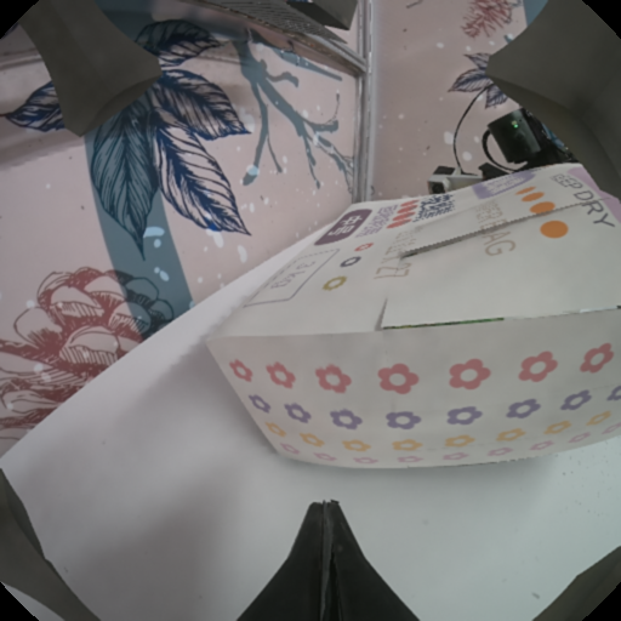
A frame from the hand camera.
1. Say the depth of the point at 75,109.
about 0.9 cm
2. I need the depth offset of the point at 206,313 relative to the point at 86,348, please.
about 9.1 cm
3. How far is the white paper bag at pixel 306,342 to the point at 197,479?
about 14.4 cm
4. Pick the nearer of the white paper bag at pixel 306,342 and the point at 75,436.
the white paper bag at pixel 306,342
5. Say the depth of the point at 507,450.
about 10.5 cm
6. what depth is the point at 359,376 at
about 9.4 cm
7. The point at 197,479 is how far from the camera?
about 15.9 cm
